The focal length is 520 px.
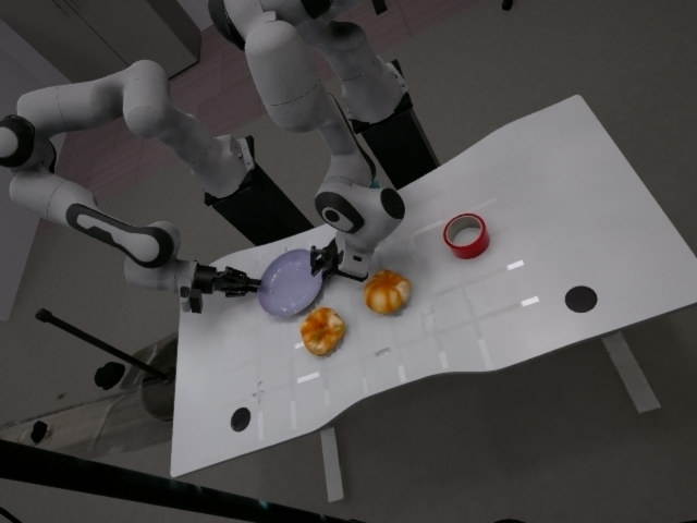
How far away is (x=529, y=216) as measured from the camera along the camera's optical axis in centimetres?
114.9

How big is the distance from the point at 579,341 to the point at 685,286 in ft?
0.678

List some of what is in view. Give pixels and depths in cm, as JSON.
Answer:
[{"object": "orange striped bread", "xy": [327, 325], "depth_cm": 120.7}, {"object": "purple plate", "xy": [279, 287], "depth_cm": 138.2}, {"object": "red tape", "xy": [463, 218], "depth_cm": 117.8}]

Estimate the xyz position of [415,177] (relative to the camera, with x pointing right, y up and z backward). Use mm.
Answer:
(201, 254, -1554)

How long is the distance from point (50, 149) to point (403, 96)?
91.6cm

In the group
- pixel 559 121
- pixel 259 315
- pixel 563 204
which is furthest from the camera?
pixel 259 315

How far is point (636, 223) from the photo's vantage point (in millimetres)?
1030

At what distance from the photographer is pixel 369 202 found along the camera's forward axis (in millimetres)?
1028

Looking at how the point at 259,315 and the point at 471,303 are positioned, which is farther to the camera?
the point at 259,315

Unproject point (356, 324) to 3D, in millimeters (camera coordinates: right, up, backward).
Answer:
(19, -147, -1214)

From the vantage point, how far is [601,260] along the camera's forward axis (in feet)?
3.361

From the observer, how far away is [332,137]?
3.449 ft

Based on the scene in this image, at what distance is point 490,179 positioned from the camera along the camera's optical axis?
4.101 feet

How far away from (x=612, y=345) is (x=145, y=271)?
136.0cm

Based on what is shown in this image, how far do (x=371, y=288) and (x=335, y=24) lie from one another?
63.4 cm

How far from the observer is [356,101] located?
4.425 feet

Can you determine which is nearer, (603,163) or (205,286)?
(603,163)

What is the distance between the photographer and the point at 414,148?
4.806 ft
